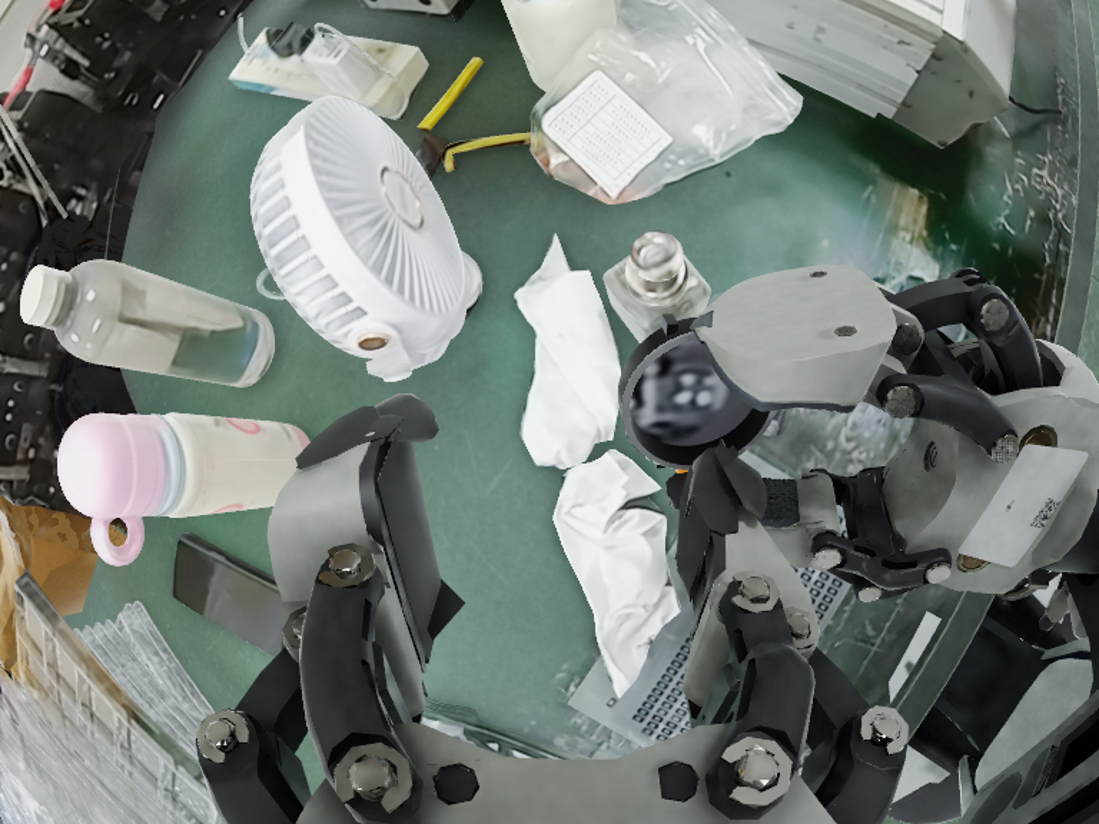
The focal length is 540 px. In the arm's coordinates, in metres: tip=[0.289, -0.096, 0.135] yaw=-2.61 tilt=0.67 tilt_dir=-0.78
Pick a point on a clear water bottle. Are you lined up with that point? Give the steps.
Clear water bottle: pixel (149, 319)
Where the gripper would land if lowered straight down: (618, 456)
Offset right in the image ≈ -0.292 m
Offset up in the image ≈ 0.086 m
Image right, in the arm's axes = (cos(yaw), sin(yaw)) = (cos(-2.61), sin(-2.61)) = (-0.862, -0.507)
Image up, in the arm's axes = (-sin(yaw), cos(yaw)) = (0.507, -0.862)
Move = offset right × image right + offset up × image up = -0.292 × (-0.862, -0.507) + 0.086 × (0.507, -0.862) = (0.295, 0.074) m
New position = tip + move = (0.289, -0.096) + (0.295, 0.074) = (0.584, -0.022) m
Length of the move = √(0.295² + 0.074²) = 0.304 m
Lined up (within 0.02 m)? 0.304 ≥ 0.02, so no
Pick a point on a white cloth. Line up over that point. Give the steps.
White cloth: pixel (623, 535)
Where the gripper would land if lowered straight down: (618, 456)
Offset right in the image ≈ 0.003 m
Offset up in the image ≈ -0.053 m
Image right, in the arm's axes = (cos(yaw), sin(yaw)) = (cos(-2.61), sin(-2.61)) = (-0.862, -0.507)
Image up, in the arm's axes = (-sin(yaw), cos(yaw)) = (0.507, -0.862)
Move = offset right × image right + offset up × image up = 0.003 × (-0.862, -0.507) + (-0.053) × (0.507, -0.862) = (-0.029, 0.044) m
New position = tip + move = (0.289, -0.096) + (-0.029, 0.044) = (0.260, -0.052) m
Length of the move = √((-0.029)² + 0.044²) = 0.053 m
Lined up before the move (within 0.02 m)? 0.053 ≥ 0.02, so no
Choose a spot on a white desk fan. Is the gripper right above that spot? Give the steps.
White desk fan: pixel (328, 165)
Where the gripper would land if lowered straight down: (618, 456)
Offset right in the image ≈ -0.112 m
Offset up in the image ≈ 0.129 m
Image right, in the arm's axes = (cos(yaw), sin(yaw)) = (cos(-2.61), sin(-2.61)) = (-0.862, -0.507)
Image up, in the arm's axes = (-sin(yaw), cos(yaw)) = (0.507, -0.862)
Move = offset right × image right + offset up × image up = -0.112 × (-0.862, -0.507) + 0.129 × (0.507, -0.862) = (0.162, -0.054) m
New position = tip + move = (0.289, -0.096) + (0.162, -0.054) = (0.451, -0.150) m
Length of the move = √(0.162² + (-0.054)²) = 0.171 m
Lined up (within 0.02 m)? 0.171 ≥ 0.02, so no
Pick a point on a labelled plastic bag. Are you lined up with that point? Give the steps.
Labelled plastic bag: pixel (620, 90)
Where the gripper would land if lowered straight down: (618, 456)
Offset right in the image ≈ 0.010 m
Offset up in the image ≈ 0.253 m
Image right, in the arm's axes = (cos(yaw), sin(yaw)) = (cos(-2.61), sin(-2.61)) = (-0.862, -0.507)
Image up, in the arm's axes = (-sin(yaw), cos(yaw)) = (0.507, -0.862)
Move = offset right × image right + offset up × image up = 0.010 × (-0.862, -0.507) + 0.253 × (0.507, -0.862) = (0.120, -0.223) m
New position = tip + move = (0.289, -0.096) + (0.120, -0.223) = (0.409, -0.319) m
Length of the move = √(0.120² + (-0.223)²) = 0.253 m
Lined up (within 0.02 m)? 0.253 ≥ 0.02, so no
